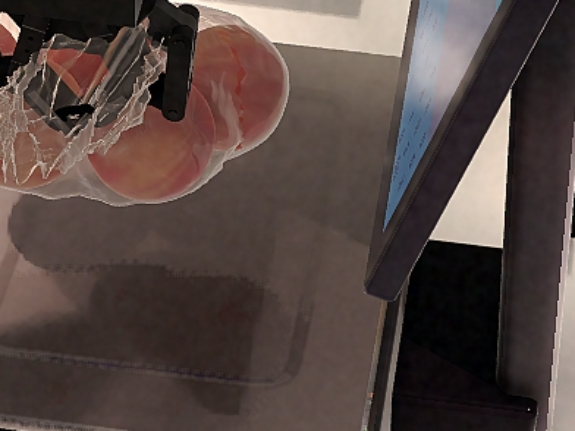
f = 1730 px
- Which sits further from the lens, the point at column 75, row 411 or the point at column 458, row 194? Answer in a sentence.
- The point at column 458, row 194 lies farther out.
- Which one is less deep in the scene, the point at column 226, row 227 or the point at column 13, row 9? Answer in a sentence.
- The point at column 13, row 9 is the nearer one.
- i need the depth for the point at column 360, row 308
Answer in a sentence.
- Its depth is about 43.3 inches.
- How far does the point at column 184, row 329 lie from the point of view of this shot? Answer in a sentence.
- Its depth is about 43.0 inches.
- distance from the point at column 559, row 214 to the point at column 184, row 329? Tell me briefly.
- About 9.8 inches, straight-line.
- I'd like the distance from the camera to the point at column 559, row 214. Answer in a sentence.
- The point at column 559, row 214 sits about 39.8 inches away.
